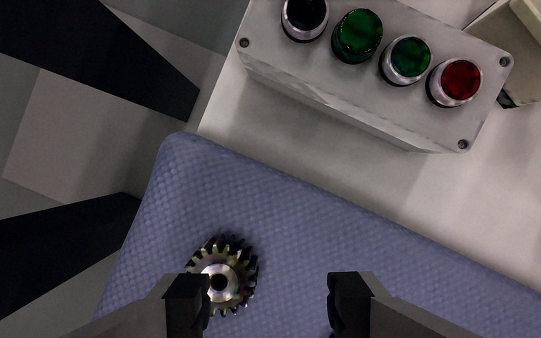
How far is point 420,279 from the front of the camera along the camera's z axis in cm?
19.0

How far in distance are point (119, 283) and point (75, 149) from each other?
106.6 cm

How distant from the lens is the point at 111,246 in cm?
81.7

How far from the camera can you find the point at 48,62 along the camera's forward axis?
1.253ft

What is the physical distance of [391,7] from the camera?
0.525 feet

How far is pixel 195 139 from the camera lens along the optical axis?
7.69 inches

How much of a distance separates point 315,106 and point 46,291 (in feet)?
2.53

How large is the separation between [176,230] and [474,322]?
0.24 metres

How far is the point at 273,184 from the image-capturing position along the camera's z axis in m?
0.19

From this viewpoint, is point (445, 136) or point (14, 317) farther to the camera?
point (14, 317)

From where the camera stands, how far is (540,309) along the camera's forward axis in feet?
0.63

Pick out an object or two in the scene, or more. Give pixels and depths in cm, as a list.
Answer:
- grey button box (368,53): 15.0 cm

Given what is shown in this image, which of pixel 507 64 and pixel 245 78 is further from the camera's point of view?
pixel 245 78

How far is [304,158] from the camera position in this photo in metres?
0.23

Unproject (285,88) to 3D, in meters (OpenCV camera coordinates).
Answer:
(0.012, -0.065, 0.202)

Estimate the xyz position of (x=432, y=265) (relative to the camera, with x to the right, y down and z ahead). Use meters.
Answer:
(0.123, 0.073, 0.190)

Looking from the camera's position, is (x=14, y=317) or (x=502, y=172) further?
(x=14, y=317)

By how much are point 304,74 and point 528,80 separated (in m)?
0.17
